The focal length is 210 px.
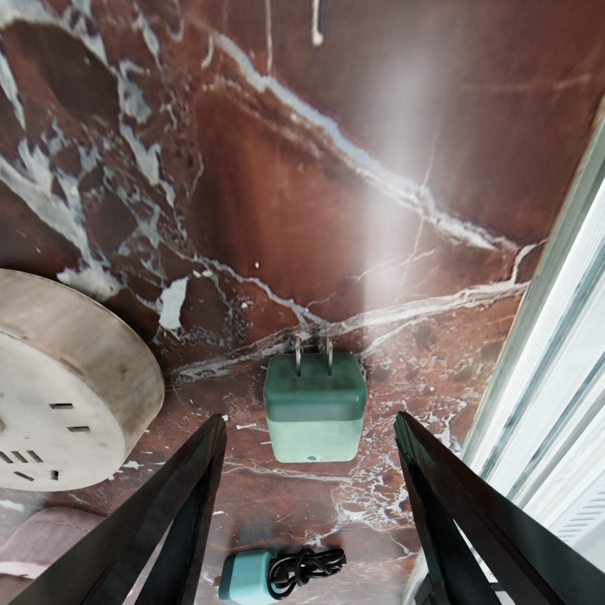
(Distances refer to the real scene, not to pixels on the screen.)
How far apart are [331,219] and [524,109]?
0.064 m

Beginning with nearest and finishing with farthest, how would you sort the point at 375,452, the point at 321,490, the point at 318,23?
the point at 318,23, the point at 375,452, the point at 321,490

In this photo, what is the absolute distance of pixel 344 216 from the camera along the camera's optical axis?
0.251 feet

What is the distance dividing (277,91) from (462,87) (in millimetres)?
53

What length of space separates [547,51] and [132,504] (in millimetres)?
162

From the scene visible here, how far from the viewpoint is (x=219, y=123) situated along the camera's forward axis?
6.5cm

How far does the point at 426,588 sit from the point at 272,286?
42.3cm

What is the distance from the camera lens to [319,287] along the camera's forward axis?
88mm

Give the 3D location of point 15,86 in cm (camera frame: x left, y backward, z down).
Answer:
(8.2, -6.1, -6.2)

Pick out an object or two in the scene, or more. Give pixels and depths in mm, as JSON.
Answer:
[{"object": "bundled black cable", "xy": [282, 563], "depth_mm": 195}]

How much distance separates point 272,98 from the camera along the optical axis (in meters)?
0.062

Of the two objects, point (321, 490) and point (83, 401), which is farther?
point (321, 490)

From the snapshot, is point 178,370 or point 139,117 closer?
point 139,117

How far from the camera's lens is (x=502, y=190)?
73 millimetres

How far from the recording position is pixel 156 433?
5.09 inches

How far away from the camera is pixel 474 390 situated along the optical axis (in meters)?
0.115

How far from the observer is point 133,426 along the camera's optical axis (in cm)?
8.7

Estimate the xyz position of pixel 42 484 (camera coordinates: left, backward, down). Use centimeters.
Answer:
(11.9, -9.8, 8.4)
